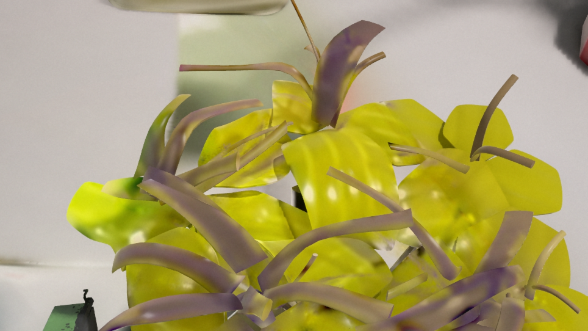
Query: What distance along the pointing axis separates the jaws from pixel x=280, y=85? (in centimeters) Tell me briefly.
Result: 0.7 centimetres from the fingertips.
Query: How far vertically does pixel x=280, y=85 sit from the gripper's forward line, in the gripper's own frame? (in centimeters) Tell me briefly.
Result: 5.1 centimetres up.
